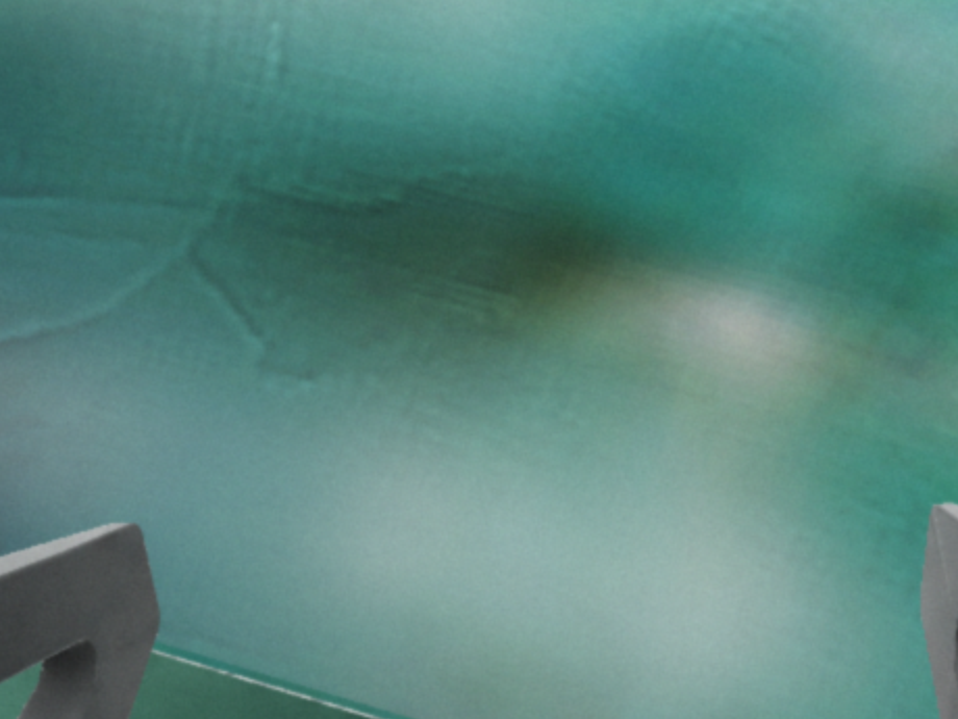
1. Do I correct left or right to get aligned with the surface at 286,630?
Confirmed: left.
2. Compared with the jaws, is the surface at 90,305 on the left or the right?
My answer: left.
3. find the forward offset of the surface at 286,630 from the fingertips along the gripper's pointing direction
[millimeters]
Approximately 117 mm.
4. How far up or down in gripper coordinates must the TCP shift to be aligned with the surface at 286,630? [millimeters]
The gripper's vertical error to the surface at 286,630, expressed in its own frame, is 98 mm down.
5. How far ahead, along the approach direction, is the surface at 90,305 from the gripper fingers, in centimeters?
Roughly 17.9 cm.
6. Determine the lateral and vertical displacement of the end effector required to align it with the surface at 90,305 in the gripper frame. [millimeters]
It's 138 mm left and 38 mm down in the gripper's frame.
